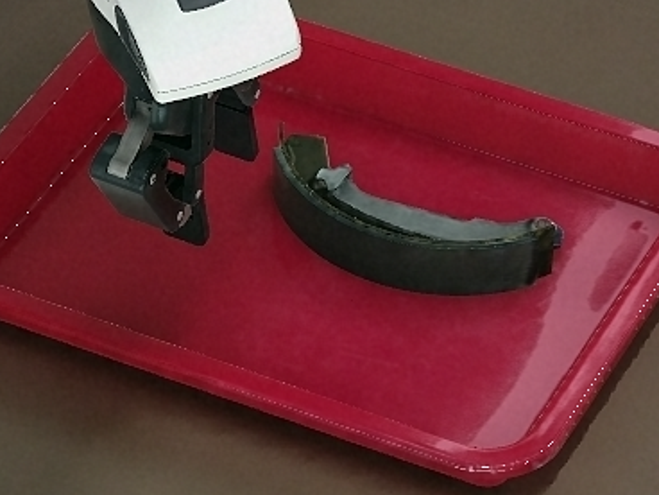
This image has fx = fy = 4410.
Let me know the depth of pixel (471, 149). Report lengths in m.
Estimated at 2.20m.
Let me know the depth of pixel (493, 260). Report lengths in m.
Estimated at 2.10m.
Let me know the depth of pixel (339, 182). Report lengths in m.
Estimated at 2.14m.
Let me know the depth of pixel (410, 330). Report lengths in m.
Estimated at 2.10m.
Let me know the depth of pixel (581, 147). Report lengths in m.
Estimated at 2.17m.
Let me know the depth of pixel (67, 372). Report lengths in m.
Estimated at 2.07m.
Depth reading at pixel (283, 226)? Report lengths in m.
Somewhere near 2.15m.
